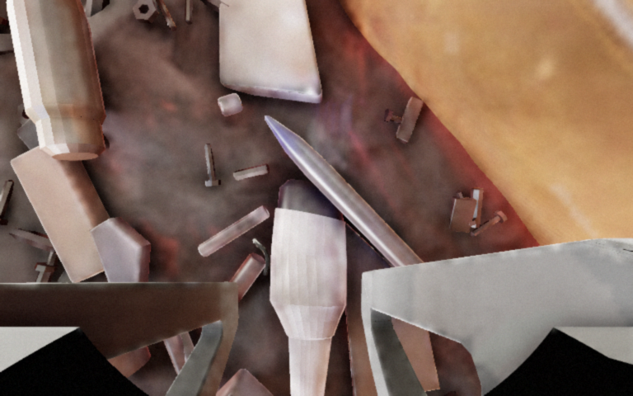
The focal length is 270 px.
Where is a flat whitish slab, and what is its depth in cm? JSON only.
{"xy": [271, 58], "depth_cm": 11.0}
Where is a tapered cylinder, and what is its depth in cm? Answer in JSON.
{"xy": [50, 31], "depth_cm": 7.0}
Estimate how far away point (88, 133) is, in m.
0.075
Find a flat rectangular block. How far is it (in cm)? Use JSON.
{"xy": [78, 204], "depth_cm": 9.2}
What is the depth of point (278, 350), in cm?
11.3
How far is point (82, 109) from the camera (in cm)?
7.3
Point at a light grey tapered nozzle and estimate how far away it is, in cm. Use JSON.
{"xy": [310, 223], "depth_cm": 9.8}
